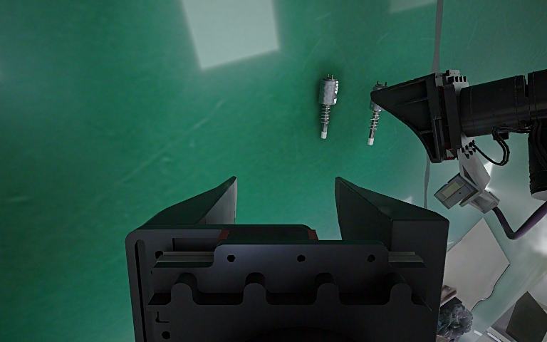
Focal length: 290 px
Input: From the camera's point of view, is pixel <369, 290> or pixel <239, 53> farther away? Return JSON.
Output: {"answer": "pixel <239, 53>"}
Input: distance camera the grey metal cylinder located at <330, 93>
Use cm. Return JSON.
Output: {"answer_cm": 38.5}
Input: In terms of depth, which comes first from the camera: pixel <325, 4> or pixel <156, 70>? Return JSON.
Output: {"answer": "pixel <156, 70>"}
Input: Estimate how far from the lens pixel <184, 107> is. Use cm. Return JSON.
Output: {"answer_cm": 32.2}
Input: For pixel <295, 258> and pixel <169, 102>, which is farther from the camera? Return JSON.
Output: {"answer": "pixel <169, 102>"}
